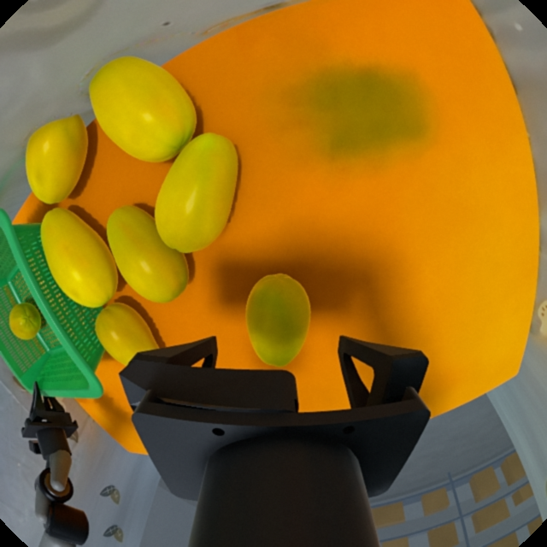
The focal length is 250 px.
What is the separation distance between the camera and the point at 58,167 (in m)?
0.18

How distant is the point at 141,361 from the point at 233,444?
0.05 meters

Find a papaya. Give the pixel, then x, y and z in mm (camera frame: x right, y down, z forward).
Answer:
[284, 297], at (9, 20, 212)

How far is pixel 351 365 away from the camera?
152 millimetres

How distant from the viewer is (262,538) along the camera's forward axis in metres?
0.03

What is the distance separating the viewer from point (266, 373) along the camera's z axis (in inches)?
3.51

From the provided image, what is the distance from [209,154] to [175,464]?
191mm

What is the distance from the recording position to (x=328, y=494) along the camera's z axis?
4.6 centimetres

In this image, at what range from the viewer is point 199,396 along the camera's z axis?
7.8cm

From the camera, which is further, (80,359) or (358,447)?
(80,359)

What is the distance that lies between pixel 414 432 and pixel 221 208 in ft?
0.62

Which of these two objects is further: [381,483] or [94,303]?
[94,303]

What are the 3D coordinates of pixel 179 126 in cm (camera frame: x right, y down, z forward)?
(-7.2, -11.3, 16.4)

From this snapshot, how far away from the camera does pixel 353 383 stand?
0.14 meters

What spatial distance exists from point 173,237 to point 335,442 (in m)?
0.18

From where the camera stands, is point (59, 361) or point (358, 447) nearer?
point (358, 447)

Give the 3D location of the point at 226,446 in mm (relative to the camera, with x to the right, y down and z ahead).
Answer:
(-15, 55, 66)

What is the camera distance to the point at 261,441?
0.06 metres
